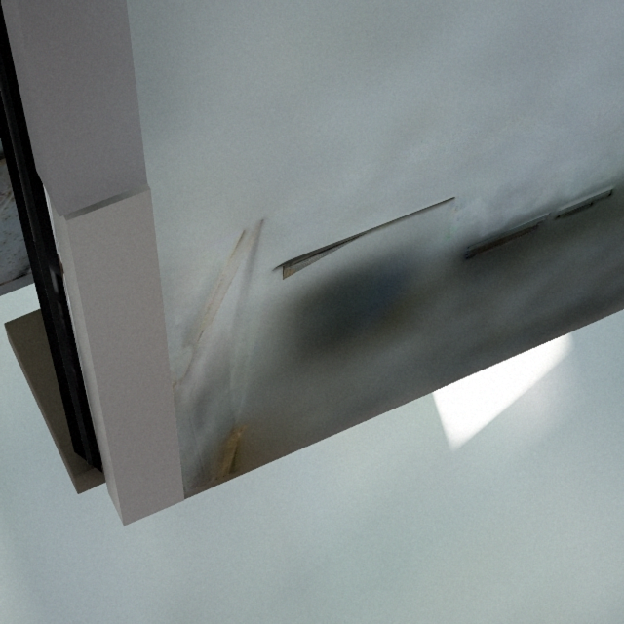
How far is pixel (38, 273) from me, looking through this camera? roughly 3.83m
the depth at pixel (52, 80)? roughly 3.02m
Tell me which of pixel (41, 295) and pixel (61, 416) sits nearer to the lens. pixel (41, 295)
distance from pixel (41, 295) to pixel (39, 264)? roughly 0.15m
Pixel (39, 264) or pixel (36, 25), farther from camera? pixel (39, 264)
From this vantage point, how far off is pixel (58, 194)? roughly 3.31m
